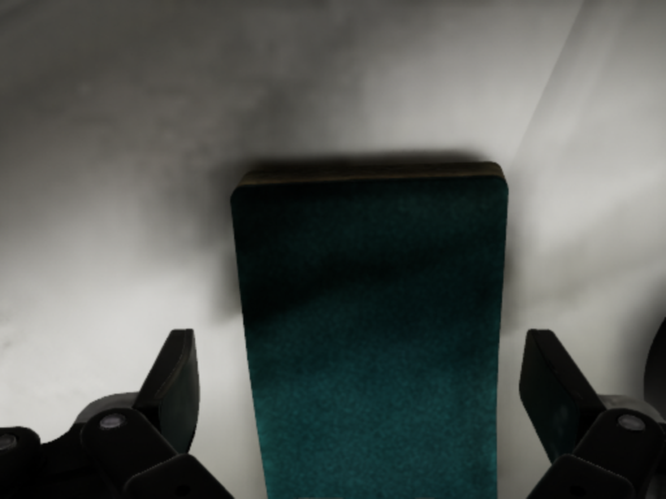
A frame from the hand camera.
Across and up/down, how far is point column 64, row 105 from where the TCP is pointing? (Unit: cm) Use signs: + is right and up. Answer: -7.9, 6.4
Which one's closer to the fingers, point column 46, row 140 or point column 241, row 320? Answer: point column 241, row 320
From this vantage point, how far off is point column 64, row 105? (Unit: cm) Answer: 15.4
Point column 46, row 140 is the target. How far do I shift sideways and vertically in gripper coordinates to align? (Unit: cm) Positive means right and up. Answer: -8.5, 5.5
